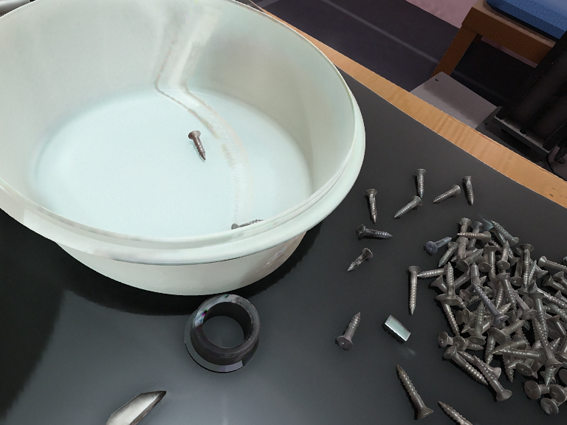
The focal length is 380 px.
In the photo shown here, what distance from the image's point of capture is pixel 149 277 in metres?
0.126

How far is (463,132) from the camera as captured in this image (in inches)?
11.17

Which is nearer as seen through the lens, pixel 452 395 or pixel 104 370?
pixel 104 370

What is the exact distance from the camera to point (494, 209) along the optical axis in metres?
0.223

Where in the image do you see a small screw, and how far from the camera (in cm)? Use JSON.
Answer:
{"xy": [550, 404], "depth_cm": 15.3}

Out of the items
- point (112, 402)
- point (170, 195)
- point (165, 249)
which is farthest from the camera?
point (170, 195)

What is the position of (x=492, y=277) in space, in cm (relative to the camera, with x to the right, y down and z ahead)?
(10.0, 3.1, 18.1)

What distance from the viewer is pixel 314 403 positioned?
0.137 m

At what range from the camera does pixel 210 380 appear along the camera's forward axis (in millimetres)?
133

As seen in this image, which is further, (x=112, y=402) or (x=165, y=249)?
(x=112, y=402)

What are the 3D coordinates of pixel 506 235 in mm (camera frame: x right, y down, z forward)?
(120, 12, 203)

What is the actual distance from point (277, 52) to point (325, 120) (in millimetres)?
45

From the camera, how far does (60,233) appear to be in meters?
0.099

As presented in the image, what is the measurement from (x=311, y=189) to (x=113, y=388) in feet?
0.392

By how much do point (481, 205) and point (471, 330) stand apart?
93 mm

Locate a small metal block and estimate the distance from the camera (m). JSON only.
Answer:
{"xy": [390, 326], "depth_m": 0.157}

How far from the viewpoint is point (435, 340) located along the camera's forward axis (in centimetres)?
16.3

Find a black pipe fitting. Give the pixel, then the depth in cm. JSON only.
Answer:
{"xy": [251, 326], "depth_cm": 13.3}

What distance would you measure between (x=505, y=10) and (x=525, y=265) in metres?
1.588

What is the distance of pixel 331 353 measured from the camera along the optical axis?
149 millimetres
